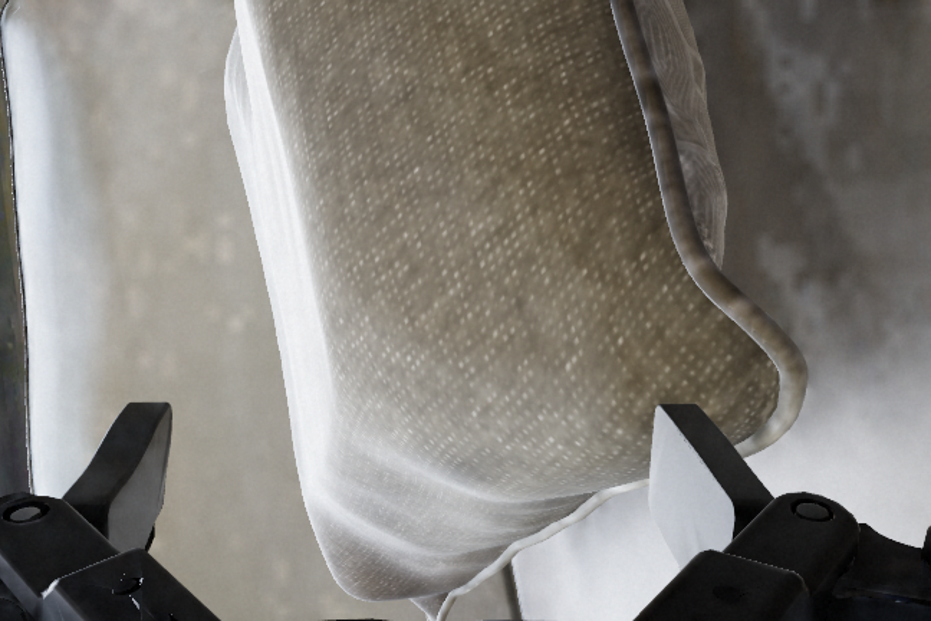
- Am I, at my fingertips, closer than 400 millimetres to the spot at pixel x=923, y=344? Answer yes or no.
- yes
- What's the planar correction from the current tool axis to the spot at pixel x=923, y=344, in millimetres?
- right: 163 millimetres / down: 22 millimetres
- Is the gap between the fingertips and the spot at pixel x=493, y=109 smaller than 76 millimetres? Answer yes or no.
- no
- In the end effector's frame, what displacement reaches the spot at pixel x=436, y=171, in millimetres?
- right: 9 millimetres / up: 35 millimetres / forward: 84 millimetres
